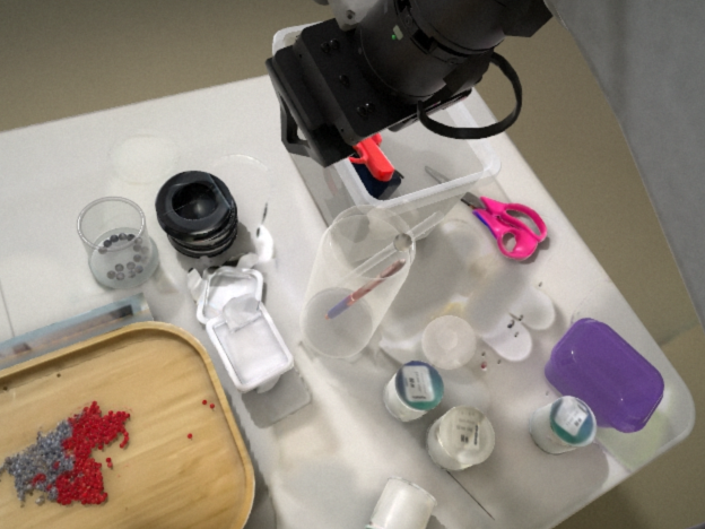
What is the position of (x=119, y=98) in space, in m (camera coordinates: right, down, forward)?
(-0.645, -0.458, 1.595)

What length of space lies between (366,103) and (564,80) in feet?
6.30

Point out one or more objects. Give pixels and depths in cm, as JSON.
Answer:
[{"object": "wooden tray", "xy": [138, 369], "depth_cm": 51.8}, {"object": "white cylinder", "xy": [566, 430], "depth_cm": 55.2}, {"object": "black spool", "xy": [190, 201], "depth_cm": 59.4}, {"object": "tall clear cup", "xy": [333, 306], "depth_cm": 47.9}, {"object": "white plastic case", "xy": [250, 327], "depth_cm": 55.0}]

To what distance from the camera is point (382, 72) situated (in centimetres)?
29.7

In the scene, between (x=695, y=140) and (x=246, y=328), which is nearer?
(x=695, y=140)

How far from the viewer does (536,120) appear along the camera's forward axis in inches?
73.81

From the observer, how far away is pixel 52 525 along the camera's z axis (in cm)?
45.4

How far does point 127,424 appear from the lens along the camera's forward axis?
1.628 feet

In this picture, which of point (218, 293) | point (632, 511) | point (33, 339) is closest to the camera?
point (33, 339)

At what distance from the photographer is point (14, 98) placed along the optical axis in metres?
1.53

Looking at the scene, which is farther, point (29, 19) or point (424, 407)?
point (29, 19)

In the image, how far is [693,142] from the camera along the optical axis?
0.14m

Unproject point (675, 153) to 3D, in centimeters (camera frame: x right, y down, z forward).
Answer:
(8.3, -2.9, 14.7)

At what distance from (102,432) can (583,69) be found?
80.58 inches

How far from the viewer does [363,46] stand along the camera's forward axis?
299mm

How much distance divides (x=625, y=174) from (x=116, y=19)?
1651mm

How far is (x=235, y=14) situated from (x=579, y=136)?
1.18 meters

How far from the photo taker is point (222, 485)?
1.604 ft
